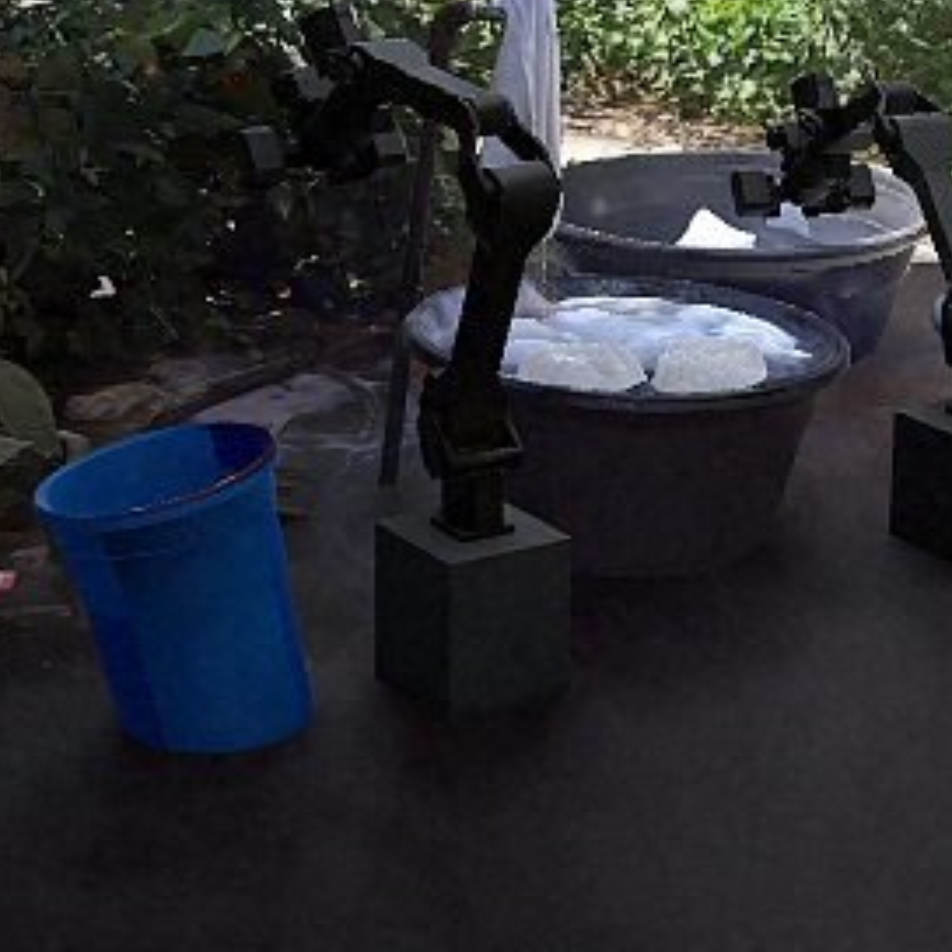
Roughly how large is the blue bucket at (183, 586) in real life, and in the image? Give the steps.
True size ≈ 32.8 cm
Edges: (150, 434), (192, 752)
Apparent size = √((192 - 150)² + (752 - 434)²) = 321 px
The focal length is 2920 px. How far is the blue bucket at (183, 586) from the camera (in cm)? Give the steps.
Distance = focal length × true size / apparent size = 2920 × 32.8 / 321 = 298.4 cm
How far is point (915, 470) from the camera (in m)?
3.232
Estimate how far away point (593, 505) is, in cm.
312.8
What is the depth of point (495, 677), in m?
2.845
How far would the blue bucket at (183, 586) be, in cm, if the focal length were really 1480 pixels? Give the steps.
Distance = focal length × true size / apparent size = 1480 × 32.8 / 321 = 151.2 cm
